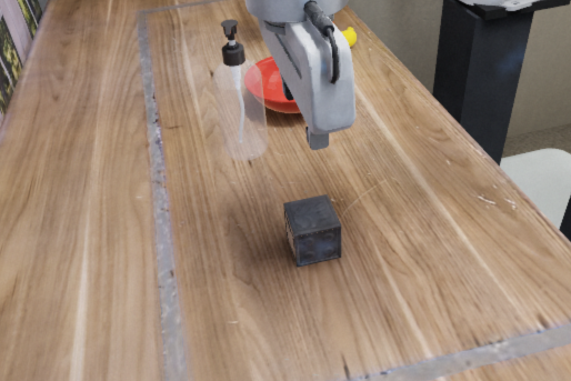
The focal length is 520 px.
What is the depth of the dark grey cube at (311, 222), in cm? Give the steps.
Actual size ≈ 7.6 cm
Edges: (306, 198), (320, 262)
Size in pixels = √((320 - 306)² + (262 - 198)²) = 66 px
Distance = focal length × actual size / size in pixels = 520 × 7.6 / 66 = 59.9 cm
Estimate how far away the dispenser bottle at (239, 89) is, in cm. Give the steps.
Actual size ≈ 6.7 cm
Edges: (214, 93), (262, 86)
Size in pixels = √((262 - 214)² + (93 - 86)²) = 49 px
Distance = focal length × actual size / size in pixels = 520 × 6.7 / 49 = 71.1 cm
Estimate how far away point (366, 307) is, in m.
0.553
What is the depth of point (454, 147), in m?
0.759
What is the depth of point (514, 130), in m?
2.122
